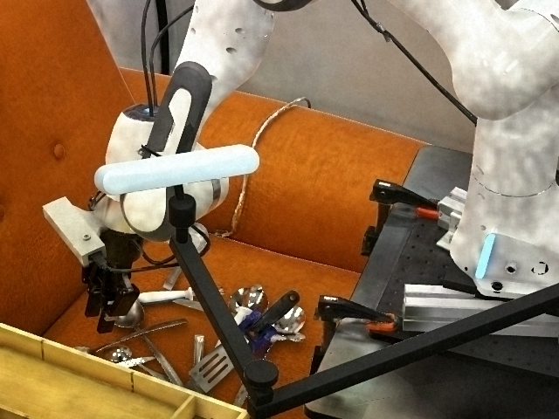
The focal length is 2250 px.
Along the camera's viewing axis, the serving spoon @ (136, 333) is 342 cm out.
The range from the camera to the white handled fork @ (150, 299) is 349 cm.
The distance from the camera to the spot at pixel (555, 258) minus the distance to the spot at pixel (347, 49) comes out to -74 cm.
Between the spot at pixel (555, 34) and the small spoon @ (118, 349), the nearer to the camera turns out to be the spot at pixel (555, 34).
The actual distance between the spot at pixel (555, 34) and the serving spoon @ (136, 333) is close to 95 cm.
